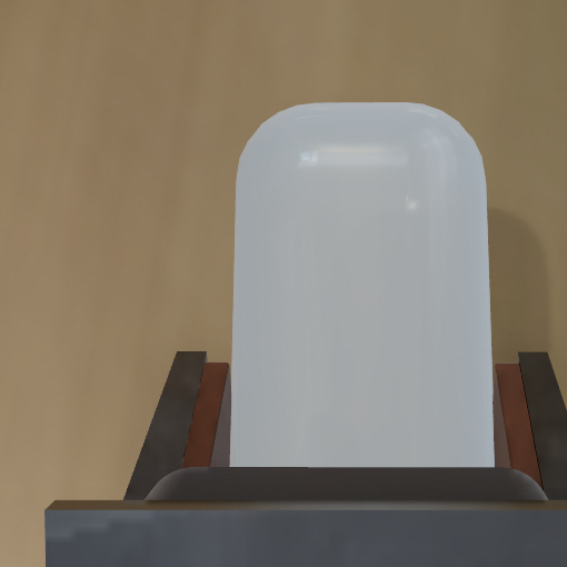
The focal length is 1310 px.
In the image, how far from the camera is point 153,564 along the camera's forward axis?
0.060 m

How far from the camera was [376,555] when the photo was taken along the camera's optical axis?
60 mm

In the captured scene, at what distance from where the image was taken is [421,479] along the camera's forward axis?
2.87 inches

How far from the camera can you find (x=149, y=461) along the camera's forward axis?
0.145 meters

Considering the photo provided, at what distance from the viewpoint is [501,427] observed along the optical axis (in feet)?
0.501

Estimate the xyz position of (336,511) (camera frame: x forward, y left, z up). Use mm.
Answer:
(60, -2, -11)

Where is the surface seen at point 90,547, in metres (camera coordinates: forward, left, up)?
(0.061, 0.009, -0.012)

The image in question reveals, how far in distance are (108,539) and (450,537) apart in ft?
0.052

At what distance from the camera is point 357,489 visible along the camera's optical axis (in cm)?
7.1

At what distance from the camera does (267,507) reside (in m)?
0.060

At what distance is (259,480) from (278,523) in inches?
0.54

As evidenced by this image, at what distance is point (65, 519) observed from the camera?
0.061 meters

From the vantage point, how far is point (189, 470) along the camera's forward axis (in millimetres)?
77

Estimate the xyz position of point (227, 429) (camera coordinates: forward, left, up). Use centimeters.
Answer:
(16.2, 0.7, -1.8)
